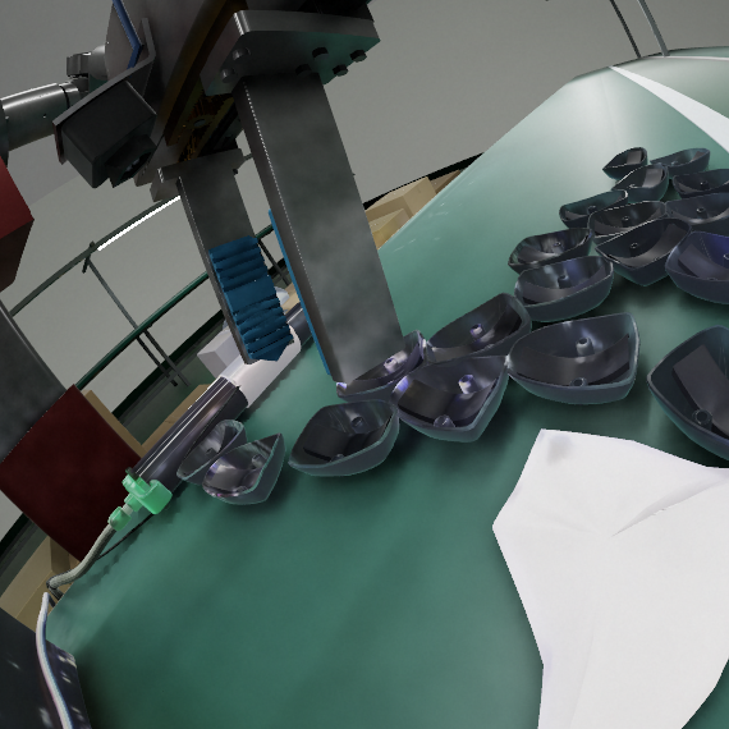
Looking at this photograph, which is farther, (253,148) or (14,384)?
(14,384)

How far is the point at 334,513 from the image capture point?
5.24 inches

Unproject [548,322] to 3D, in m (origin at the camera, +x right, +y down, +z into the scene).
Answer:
(0.078, -0.018, 0.154)

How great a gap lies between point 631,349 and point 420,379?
0.080 m

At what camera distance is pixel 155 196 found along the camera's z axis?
0.445 feet

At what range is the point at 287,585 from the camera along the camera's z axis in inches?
4.52

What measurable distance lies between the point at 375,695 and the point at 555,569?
5.3 cm

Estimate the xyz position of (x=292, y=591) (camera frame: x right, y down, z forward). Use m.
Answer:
(-0.024, 0.075, 0.112)

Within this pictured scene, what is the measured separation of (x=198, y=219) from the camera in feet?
0.436

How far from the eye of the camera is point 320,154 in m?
0.086

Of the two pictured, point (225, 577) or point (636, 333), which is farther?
point (225, 577)

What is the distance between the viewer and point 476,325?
163mm

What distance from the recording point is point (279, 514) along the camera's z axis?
0.148 metres

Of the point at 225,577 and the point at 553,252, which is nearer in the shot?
the point at 225,577

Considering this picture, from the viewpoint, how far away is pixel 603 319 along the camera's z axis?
0.114 metres

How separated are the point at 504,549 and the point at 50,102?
0.665 meters

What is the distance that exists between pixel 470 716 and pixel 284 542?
3.63 inches
